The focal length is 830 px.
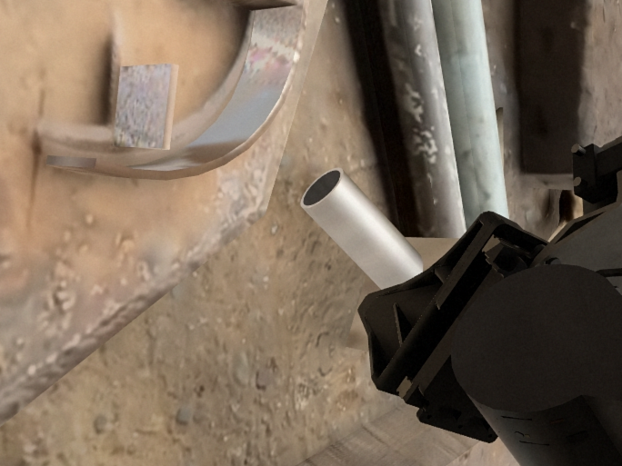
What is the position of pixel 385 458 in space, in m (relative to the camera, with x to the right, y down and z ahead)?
(0.043, 0.131, 0.483)

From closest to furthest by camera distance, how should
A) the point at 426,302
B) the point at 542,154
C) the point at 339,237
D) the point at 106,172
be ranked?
1. the point at 106,172
2. the point at 426,302
3. the point at 339,237
4. the point at 542,154

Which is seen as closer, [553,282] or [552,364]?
[552,364]

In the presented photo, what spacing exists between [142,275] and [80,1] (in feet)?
0.310

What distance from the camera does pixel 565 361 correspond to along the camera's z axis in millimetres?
247

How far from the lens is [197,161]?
10.96 inches

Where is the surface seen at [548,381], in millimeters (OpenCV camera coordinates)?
(70, 44, 246)

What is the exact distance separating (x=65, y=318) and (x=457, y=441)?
0.301 meters

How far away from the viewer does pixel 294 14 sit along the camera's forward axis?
31.0cm

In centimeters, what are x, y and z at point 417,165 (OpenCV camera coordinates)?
(6.3, -4.0, 49.3)

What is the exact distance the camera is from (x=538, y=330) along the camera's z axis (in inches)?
10.25

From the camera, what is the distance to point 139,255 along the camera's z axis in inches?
11.40

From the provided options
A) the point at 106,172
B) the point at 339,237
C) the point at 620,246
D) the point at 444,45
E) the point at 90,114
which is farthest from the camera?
the point at 444,45

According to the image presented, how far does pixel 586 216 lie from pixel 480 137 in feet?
0.574

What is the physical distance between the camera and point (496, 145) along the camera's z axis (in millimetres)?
528

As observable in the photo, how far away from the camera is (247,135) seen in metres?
0.291

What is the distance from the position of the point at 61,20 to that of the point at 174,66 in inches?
1.48

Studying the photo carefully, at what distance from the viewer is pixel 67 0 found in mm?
257

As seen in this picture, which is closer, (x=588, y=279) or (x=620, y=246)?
(x=588, y=279)

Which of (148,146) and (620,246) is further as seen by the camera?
(620,246)

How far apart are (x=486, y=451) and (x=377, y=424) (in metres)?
0.068

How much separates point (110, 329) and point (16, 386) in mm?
38

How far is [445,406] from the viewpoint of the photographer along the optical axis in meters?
0.390
